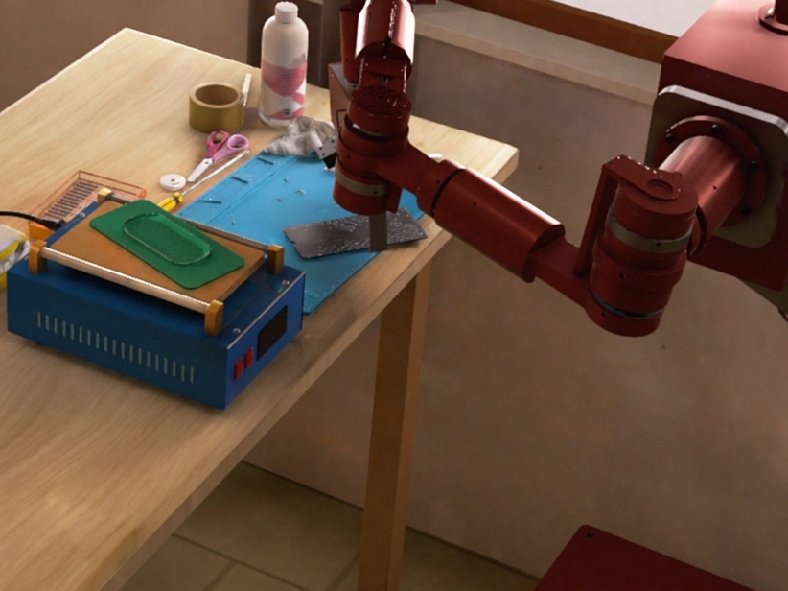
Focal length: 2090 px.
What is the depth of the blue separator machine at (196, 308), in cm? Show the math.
True size ≈ 29.2 cm
Endpoints: (30, 248), (288, 342)
Size in the image = sqrt((288 - 30)^2 + (342 - 248)^2) = 275 px
Distance = focal length * true size / size in the image = 2090 * 29.2 / 275 = 221.9 cm
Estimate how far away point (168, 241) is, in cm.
224.3
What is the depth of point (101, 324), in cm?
219.4
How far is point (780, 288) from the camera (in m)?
2.161
